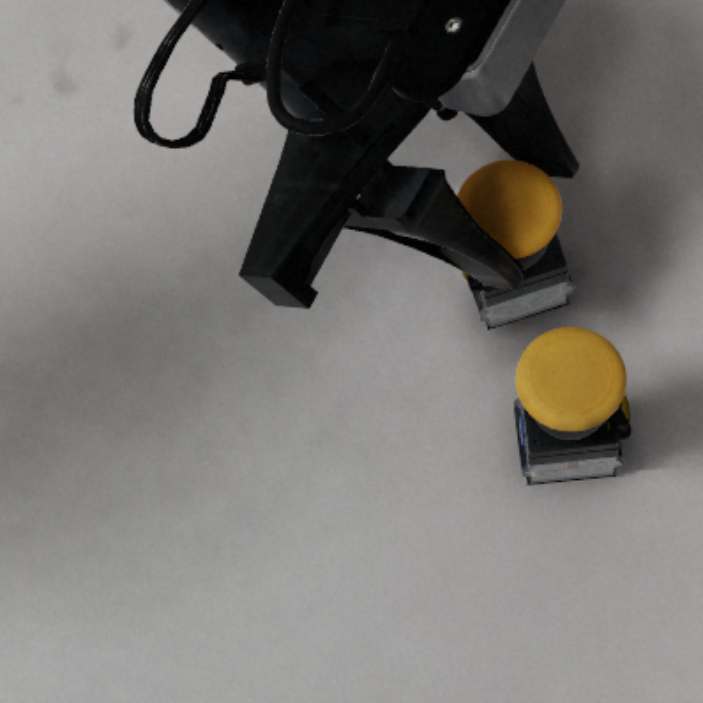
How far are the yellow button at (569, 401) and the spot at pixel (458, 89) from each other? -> 14.0 centimeters
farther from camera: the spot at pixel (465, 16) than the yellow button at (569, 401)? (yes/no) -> no
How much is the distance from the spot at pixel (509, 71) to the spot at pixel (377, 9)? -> 4.4 centimeters
